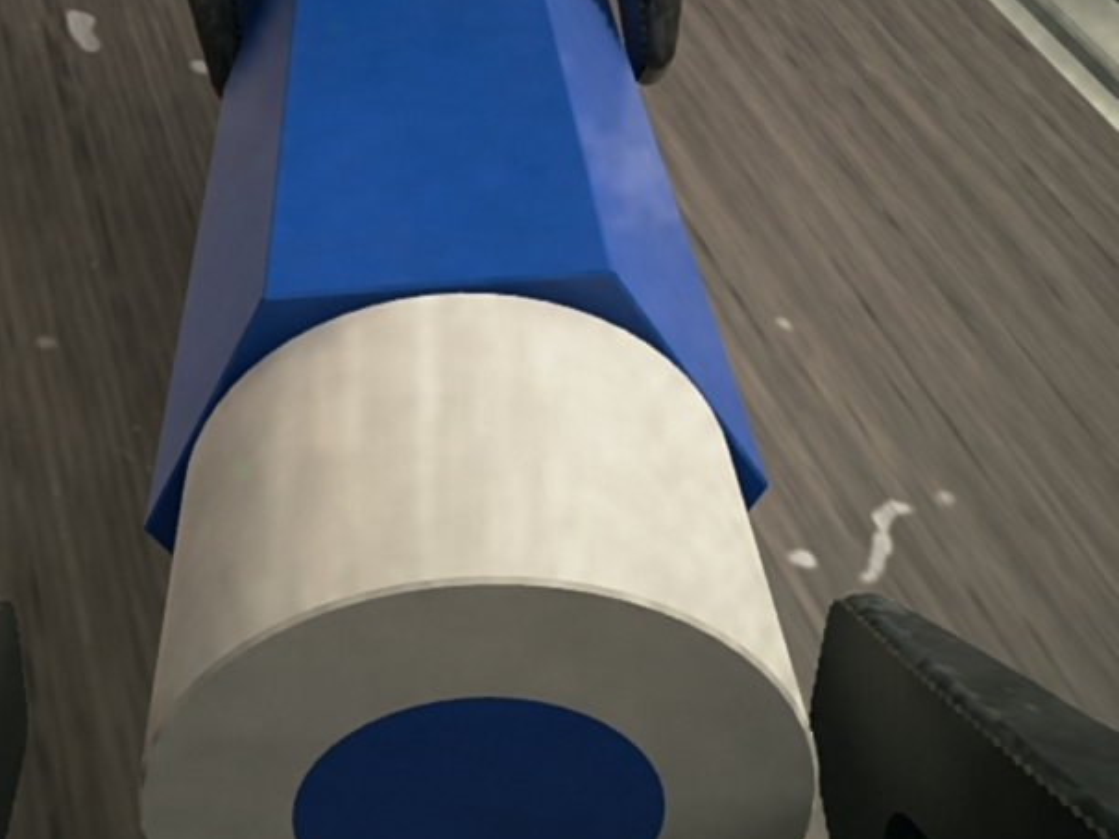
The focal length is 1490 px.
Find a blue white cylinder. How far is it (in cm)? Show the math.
Position in the image: (386, 721)
Opposite edges: (144, 746), (762, 564)
Span in pixels = sqrt((762 - 144)^2 + (746 - 564)^2) = 644 px
Real span ≈ 3.7 cm
Depth = focal length * real span / span in pixels = 1490 * 3.7 / 644 = 8.6 cm
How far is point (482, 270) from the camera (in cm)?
9.9
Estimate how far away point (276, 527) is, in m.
0.085
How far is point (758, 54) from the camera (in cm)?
31.2
